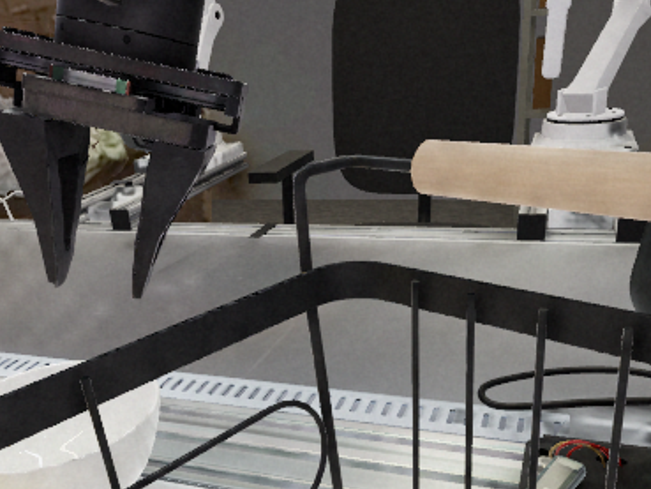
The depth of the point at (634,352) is 208 mm.
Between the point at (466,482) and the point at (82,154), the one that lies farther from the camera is the point at (82,154).
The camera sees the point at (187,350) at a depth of 224 mm.
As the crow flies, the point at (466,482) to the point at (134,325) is 442 mm.
